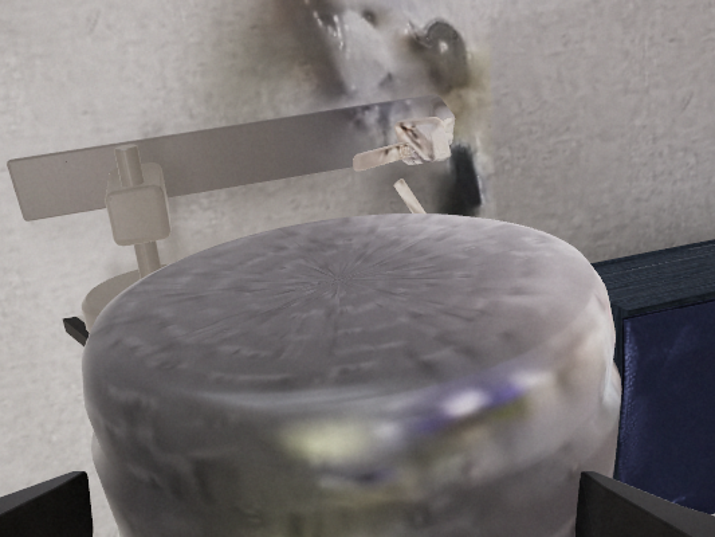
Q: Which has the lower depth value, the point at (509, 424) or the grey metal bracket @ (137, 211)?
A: point at (509, 424)
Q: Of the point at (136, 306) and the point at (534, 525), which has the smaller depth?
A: point at (534, 525)
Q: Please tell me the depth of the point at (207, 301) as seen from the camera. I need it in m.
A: 0.203
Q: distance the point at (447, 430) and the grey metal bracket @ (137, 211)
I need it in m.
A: 0.199
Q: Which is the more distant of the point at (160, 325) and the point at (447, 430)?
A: point at (160, 325)
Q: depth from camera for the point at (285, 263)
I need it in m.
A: 0.220
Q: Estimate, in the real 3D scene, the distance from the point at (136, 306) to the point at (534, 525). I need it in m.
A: 0.093
